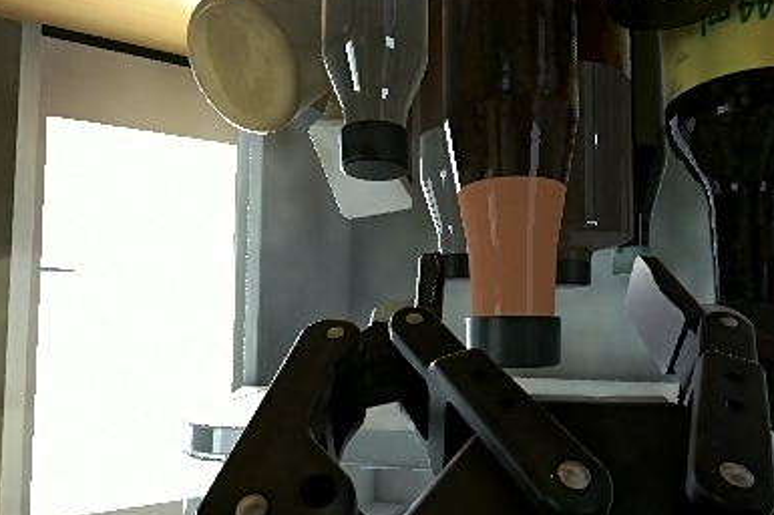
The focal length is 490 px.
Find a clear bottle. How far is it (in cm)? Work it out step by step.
Position in the image: (382, 37)
Edges: (329, 76), (421, 76)
Span in the image = 421 - 329 = 92 px
Real span ~ 4.0 cm
Depth = focal length * real span / span in the image = 490 * 4.0 / 92 = 21.3 cm
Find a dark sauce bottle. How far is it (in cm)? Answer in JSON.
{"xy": [750, 117], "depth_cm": 21.4}
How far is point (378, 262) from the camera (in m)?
0.40
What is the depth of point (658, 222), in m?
0.34
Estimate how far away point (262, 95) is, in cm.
21.0
